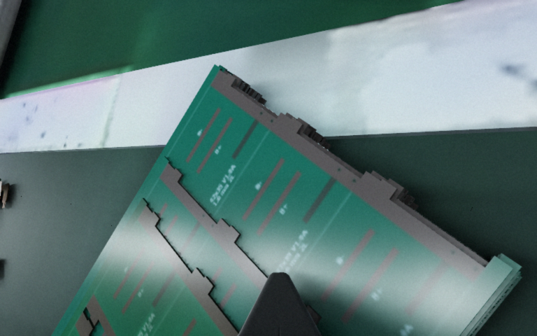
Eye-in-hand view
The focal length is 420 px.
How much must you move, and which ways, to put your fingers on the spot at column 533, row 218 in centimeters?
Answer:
Right 6.4 cm, up 2.0 cm and forward 0.6 cm
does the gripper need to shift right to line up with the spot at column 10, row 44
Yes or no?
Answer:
No
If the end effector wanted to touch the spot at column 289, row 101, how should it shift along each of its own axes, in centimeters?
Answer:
Right 0.4 cm, up 3.0 cm and forward 6.8 cm
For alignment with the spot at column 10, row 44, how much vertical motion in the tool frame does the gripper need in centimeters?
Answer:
Up 0.8 cm
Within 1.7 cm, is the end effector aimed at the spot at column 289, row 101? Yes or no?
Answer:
No
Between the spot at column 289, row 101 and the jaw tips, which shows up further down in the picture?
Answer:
The jaw tips
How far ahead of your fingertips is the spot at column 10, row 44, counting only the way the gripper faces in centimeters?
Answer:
28.6 cm
